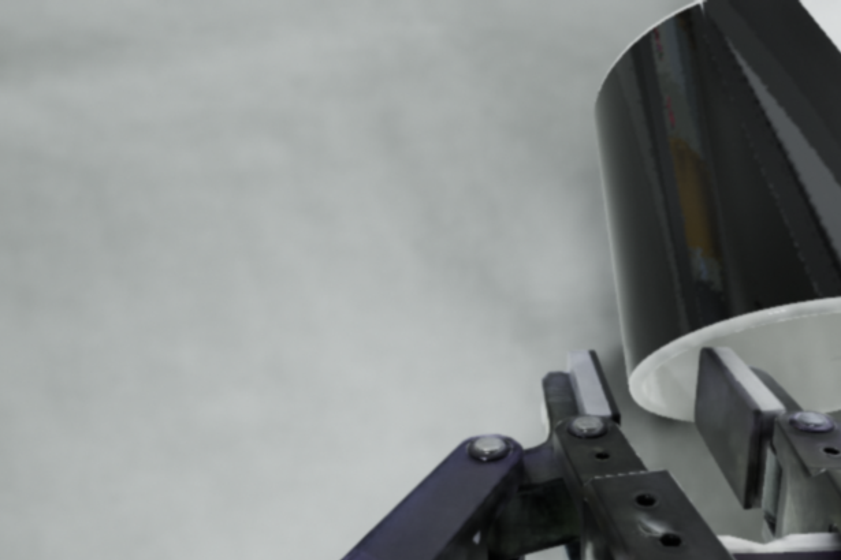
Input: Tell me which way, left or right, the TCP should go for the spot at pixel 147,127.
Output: left
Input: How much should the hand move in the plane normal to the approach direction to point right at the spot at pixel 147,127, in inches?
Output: It's 5.6 inches to the left and 2.3 inches up in the gripper's frame.
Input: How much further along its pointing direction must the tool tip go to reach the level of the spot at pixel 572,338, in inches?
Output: Still 1.6 inches.
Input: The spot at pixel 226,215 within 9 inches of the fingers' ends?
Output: yes
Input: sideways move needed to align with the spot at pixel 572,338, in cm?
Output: 1.2 centimetres to the left or so.
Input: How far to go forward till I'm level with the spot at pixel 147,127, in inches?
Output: Something like 2.3 inches.
